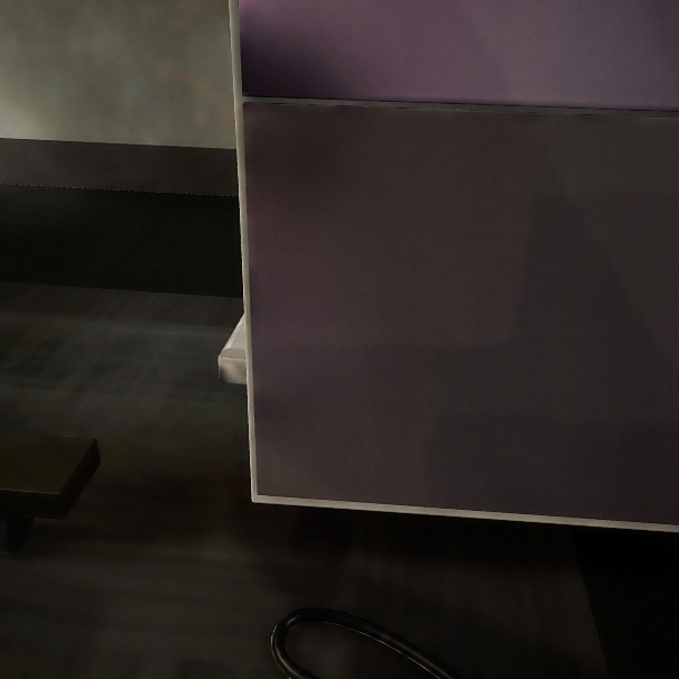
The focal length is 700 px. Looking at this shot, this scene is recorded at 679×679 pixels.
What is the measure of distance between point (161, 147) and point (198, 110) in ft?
0.377

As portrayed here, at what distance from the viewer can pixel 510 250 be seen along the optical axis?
0.418 metres

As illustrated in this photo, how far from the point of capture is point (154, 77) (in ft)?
4.590

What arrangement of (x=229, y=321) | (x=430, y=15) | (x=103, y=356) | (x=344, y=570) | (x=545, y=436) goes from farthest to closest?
(x=229, y=321)
(x=103, y=356)
(x=344, y=570)
(x=545, y=436)
(x=430, y=15)

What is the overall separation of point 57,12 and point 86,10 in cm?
6.0

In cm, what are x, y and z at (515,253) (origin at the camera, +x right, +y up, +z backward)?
(10.6, 5.1, -41.9)

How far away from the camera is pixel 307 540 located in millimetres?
571

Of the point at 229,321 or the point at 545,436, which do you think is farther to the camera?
the point at 229,321

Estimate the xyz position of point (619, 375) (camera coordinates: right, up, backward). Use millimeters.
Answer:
(181, -24, -450)

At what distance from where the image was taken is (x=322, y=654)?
47.3cm

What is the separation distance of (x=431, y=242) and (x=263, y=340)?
0.127 m

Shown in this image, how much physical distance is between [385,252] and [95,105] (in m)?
1.220

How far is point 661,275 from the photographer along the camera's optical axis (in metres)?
0.418

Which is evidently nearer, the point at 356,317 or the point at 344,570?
the point at 356,317

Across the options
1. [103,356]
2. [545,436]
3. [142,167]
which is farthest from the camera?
[142,167]

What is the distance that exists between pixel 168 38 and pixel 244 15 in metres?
1.112

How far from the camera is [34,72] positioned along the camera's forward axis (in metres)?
1.420

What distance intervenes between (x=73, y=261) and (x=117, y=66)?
0.502 m

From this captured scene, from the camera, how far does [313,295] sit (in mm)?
441

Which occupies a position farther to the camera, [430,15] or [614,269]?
[614,269]

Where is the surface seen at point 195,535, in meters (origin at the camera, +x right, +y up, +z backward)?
(-0.119, -0.162, -0.573)

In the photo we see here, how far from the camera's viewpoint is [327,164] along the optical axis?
403 mm

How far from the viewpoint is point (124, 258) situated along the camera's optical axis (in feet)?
3.748
